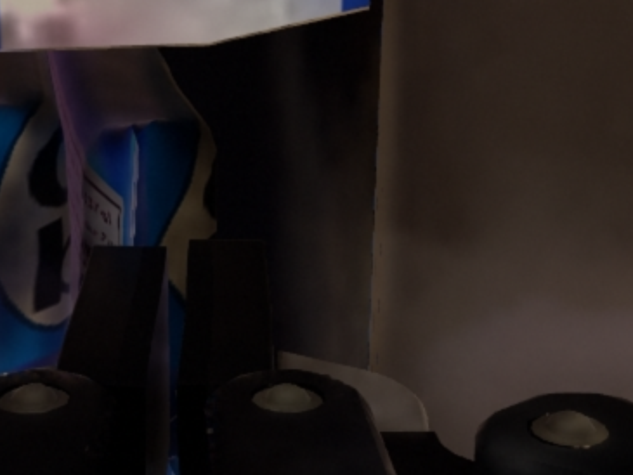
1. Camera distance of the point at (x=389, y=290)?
About 144 millimeters from the camera.
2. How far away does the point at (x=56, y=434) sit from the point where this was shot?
Roughly 101 millimeters.
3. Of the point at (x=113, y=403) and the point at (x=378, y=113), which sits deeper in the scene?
The point at (x=378, y=113) is the farther one.
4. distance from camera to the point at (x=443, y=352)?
It's 143 millimeters away.
